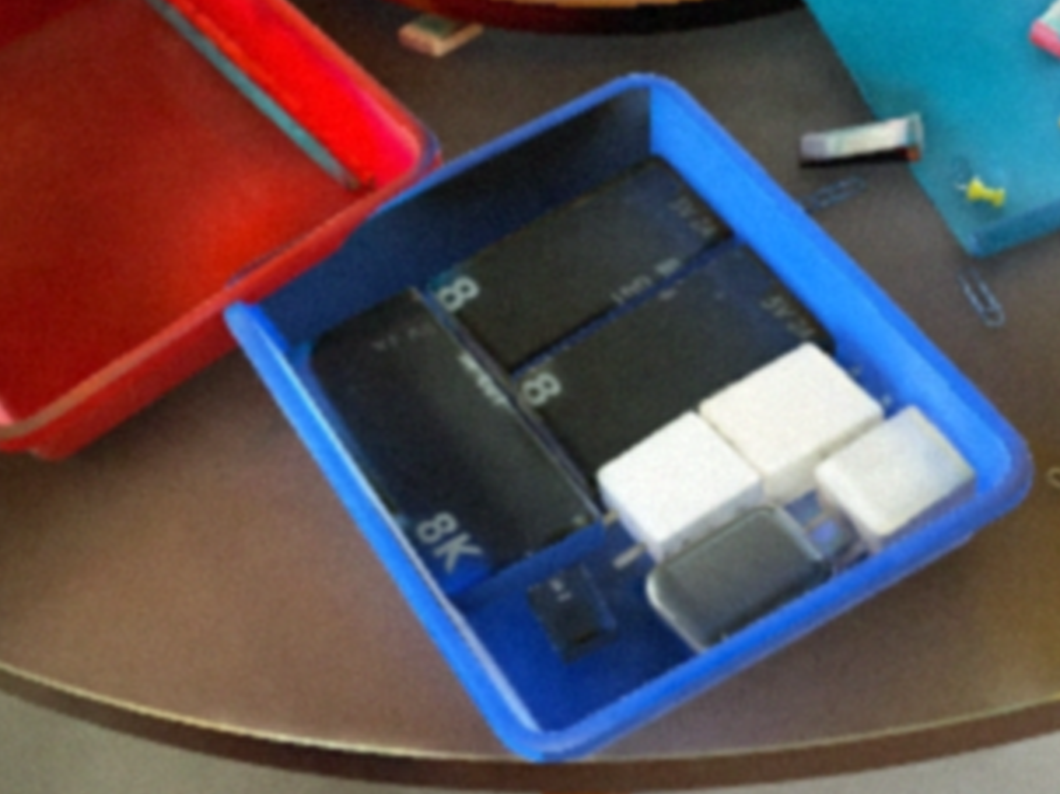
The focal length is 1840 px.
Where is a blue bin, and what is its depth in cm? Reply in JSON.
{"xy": [383, 253], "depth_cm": 73.8}
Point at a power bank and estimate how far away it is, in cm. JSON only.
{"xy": [467, 466], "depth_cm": 68.1}
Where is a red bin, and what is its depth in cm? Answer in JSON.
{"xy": [110, 138], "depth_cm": 81.7}
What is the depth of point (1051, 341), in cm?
72.3
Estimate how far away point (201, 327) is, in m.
0.699
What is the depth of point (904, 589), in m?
0.659
